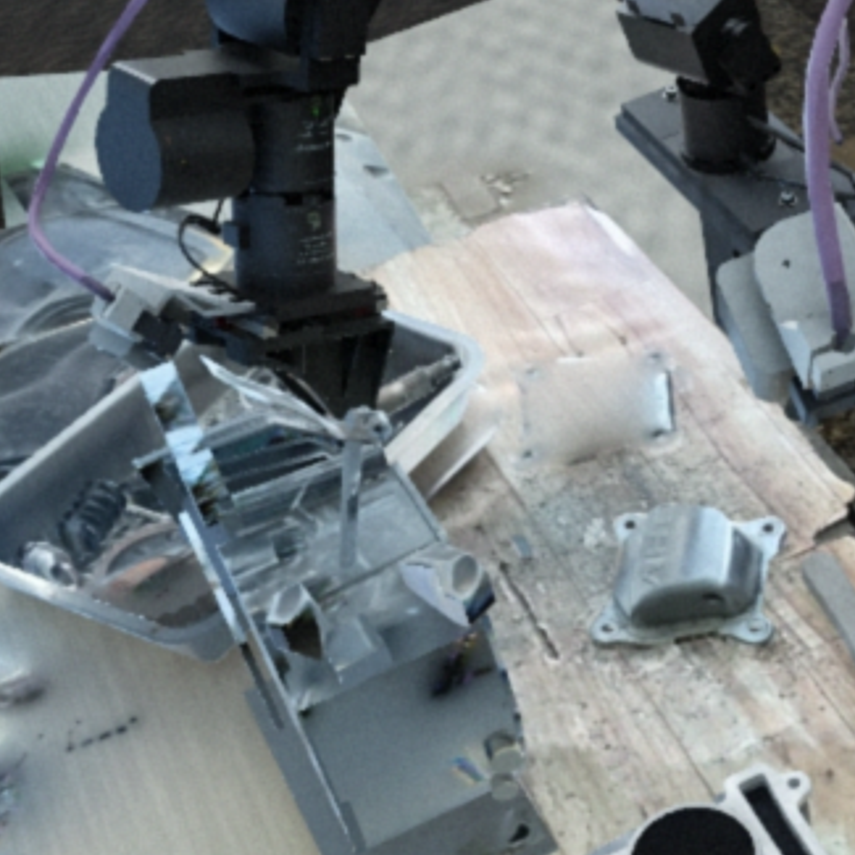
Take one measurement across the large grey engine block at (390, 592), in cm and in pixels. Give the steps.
Real size ≈ 10.6 cm
Edge pixels: (246, 662), (470, 554)
Size in pixels = √((470 - 246)² + (662 - 554)²) = 249 px
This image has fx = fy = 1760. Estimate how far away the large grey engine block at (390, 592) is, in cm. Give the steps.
Depth = focal length · real size / size in pixels = 1760 · 10.6 / 249 = 74.9 cm
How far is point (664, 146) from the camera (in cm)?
128.8
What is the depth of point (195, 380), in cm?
114.6
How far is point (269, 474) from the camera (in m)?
0.845
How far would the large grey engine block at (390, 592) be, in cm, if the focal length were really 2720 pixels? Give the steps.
Depth = focal length · real size / size in pixels = 2720 · 10.6 / 249 = 115.8 cm
